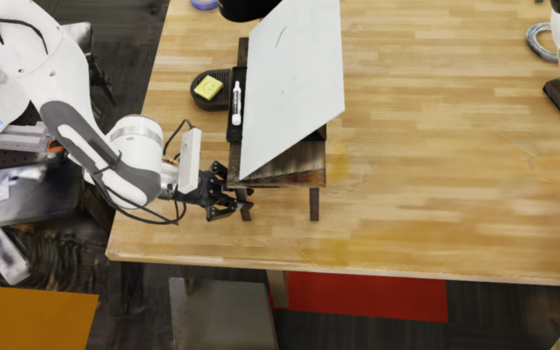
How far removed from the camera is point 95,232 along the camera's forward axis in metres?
2.09

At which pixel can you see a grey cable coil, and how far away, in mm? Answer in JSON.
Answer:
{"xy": [530, 39], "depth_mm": 1471}

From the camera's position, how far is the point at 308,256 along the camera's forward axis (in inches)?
47.71

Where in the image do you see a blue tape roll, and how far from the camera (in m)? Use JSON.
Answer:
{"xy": [202, 7], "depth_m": 1.604}

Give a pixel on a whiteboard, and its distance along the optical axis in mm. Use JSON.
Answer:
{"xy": [284, 100], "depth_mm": 1038}

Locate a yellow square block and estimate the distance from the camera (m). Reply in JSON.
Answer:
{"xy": [213, 87], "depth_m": 1.411}

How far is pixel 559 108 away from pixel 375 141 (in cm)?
46.4

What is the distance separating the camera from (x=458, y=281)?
191.8 centimetres

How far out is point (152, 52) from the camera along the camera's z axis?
8.335 ft

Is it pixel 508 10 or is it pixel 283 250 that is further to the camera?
pixel 508 10

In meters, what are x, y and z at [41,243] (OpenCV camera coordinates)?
(-0.912, 0.262, 2.081)

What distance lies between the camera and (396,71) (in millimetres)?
1458

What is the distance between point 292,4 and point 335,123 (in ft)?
1.16

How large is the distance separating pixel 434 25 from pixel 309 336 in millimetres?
1070

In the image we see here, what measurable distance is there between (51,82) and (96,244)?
53.87 inches

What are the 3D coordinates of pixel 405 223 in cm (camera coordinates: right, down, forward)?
(28.3, 11.0, 123.8)

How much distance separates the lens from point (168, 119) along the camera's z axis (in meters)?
1.42

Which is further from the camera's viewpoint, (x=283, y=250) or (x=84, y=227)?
(x=84, y=227)

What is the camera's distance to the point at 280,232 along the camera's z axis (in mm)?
1244

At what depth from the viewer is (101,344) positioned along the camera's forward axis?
1.88 meters
